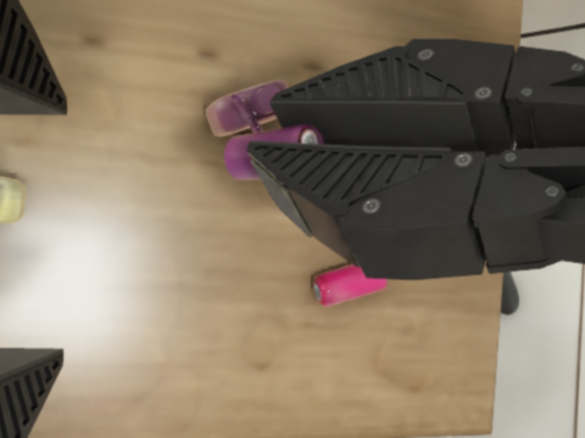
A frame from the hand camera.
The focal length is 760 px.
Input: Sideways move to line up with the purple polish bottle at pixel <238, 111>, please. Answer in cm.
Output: Right: 3.5 cm.
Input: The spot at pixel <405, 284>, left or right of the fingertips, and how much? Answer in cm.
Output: Right: 11.4 cm.
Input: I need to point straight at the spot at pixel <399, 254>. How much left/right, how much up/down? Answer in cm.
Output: Right: 9.9 cm, down: 0.7 cm.
